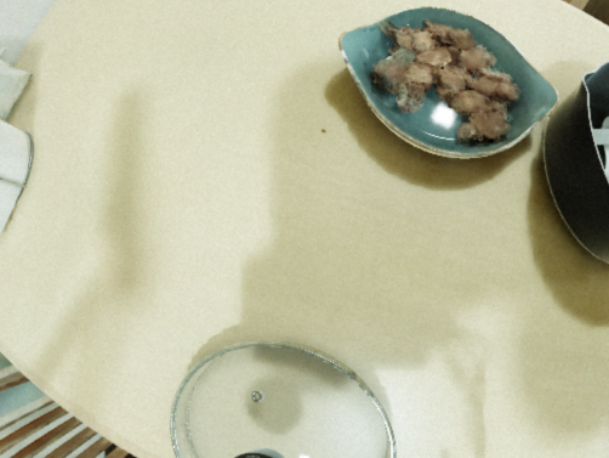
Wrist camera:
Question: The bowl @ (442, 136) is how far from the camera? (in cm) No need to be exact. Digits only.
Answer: 28

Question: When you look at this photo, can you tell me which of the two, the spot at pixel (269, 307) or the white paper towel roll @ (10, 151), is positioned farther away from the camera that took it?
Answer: white paper towel roll @ (10, 151)

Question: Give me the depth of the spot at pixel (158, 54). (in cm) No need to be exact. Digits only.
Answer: 36

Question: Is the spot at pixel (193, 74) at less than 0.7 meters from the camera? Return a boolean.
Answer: True

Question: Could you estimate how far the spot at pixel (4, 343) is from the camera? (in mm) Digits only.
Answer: 343

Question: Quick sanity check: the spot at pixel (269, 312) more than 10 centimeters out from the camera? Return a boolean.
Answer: True

